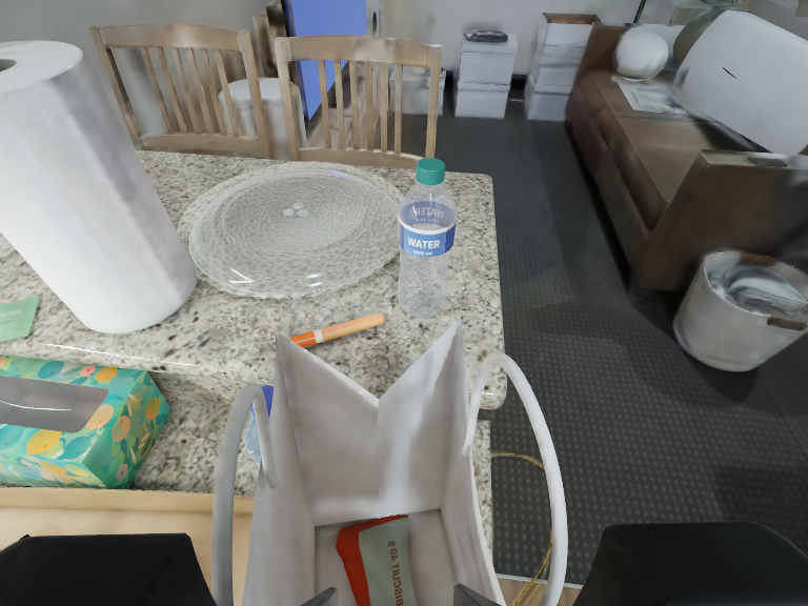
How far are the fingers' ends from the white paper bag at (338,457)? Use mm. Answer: 185
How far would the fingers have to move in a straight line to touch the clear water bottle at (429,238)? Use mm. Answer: 346
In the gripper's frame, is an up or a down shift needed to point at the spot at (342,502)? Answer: down
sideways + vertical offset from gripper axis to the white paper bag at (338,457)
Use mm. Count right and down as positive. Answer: [-43, 66]
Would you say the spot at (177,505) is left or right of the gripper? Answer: left
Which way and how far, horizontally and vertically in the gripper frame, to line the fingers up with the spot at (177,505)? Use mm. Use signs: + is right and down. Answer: [-247, 216]
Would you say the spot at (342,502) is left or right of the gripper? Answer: left
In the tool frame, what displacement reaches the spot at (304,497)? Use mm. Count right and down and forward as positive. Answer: [-83, 142, 216]
